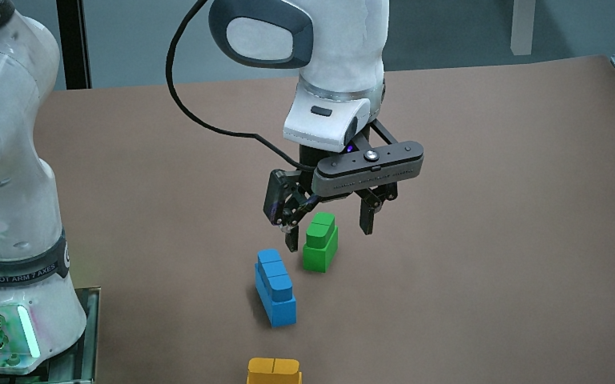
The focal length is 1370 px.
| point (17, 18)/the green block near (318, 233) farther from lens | the green block near (318, 233) |
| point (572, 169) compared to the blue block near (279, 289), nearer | the blue block near (279, 289) |
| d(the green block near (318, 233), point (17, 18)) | 0.51 metres |
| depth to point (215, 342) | 1.73 metres |
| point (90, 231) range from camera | 1.94 metres |
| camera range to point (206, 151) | 2.13 metres |
